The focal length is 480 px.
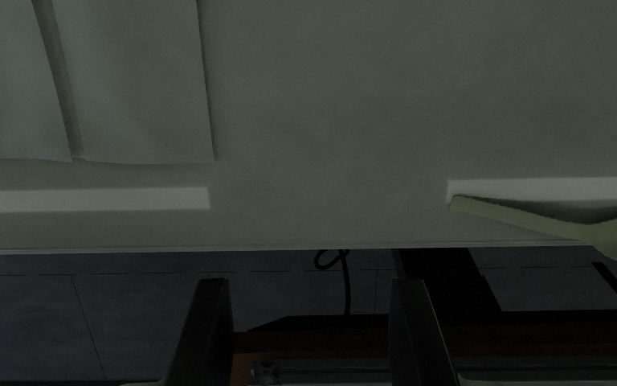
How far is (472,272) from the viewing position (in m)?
0.71

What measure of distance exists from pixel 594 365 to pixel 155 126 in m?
0.55

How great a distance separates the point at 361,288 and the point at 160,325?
653 millimetres

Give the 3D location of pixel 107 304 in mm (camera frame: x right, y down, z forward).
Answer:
(-627, 347, 1500)

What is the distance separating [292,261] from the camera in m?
1.41

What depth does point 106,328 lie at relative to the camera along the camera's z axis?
5.085 ft

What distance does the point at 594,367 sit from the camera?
0.56 meters

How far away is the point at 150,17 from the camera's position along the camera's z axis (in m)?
0.26

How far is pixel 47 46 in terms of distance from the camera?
0.888 feet

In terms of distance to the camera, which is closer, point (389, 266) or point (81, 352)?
point (389, 266)

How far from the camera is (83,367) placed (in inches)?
64.57

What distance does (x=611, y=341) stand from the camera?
55.7cm

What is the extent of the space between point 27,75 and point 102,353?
155.2 centimetres

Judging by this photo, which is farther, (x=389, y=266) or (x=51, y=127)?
(x=389, y=266)

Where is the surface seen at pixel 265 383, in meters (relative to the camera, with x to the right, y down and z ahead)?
(-0.049, 0.219, 0.553)

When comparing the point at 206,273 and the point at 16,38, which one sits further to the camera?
the point at 206,273

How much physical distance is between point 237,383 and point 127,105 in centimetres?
42.0

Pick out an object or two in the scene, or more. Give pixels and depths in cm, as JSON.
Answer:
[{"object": "plastic spoon", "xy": [593, 232], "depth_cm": 31.7}]
